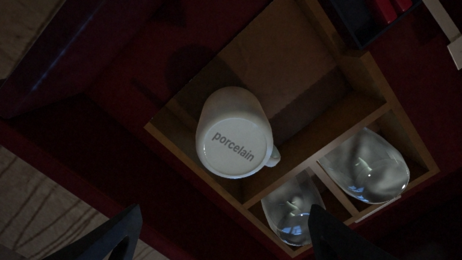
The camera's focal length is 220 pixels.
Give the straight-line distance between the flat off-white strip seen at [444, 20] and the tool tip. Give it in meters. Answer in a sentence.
Right now, the flat off-white strip seen at [444, 20] is 0.284 meters from the gripper tips.
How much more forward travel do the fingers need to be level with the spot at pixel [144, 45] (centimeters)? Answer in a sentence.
For the fingertips to be even with the spot at pixel [144, 45], the arm must advance 18.0 centimeters.
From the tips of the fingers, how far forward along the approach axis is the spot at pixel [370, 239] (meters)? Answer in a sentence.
Along where the gripper points, the separation between its tips and the spot at pixel [370, 239] is 0.175 meters.
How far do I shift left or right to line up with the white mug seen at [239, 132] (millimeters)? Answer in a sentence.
The left/right displacement of the white mug seen at [239, 132] relative to the tool tip is 11 millimeters to the right.
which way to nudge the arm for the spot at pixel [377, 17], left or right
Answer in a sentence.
Compared with the jaws, the spot at pixel [377, 17] is off to the right.
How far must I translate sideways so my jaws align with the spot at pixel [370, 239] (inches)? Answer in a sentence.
Laterally, the spot at pixel [370, 239] lies away from the gripper tips by 9.7 inches to the right.
